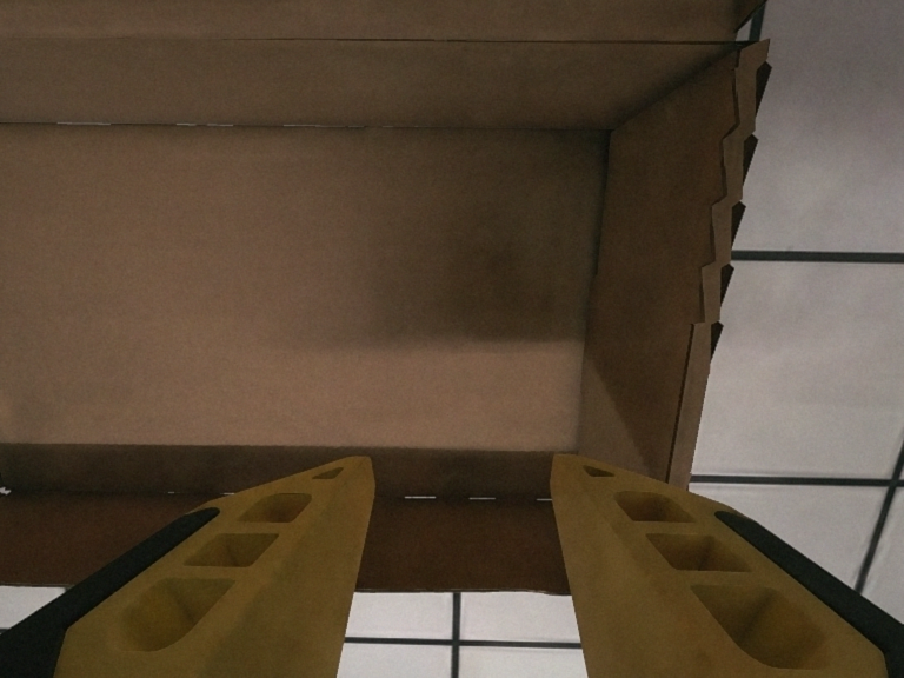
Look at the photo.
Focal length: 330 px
Centering the tool tip on the surface at (223, 290) calls for a sideways translation of 4 inches left.
The end effector points straight at the surface at (300, 181) after shifting 2 inches left and 3 inches up.
Distance from the claw tips to the surface at (466, 451) is estimated at 2 inches.
The fingertips would draw even with the surface at (300, 181) after a forward move of 3 inches.
Along where the gripper points, the separation between its tips and the surface at (223, 290) is 2 inches.
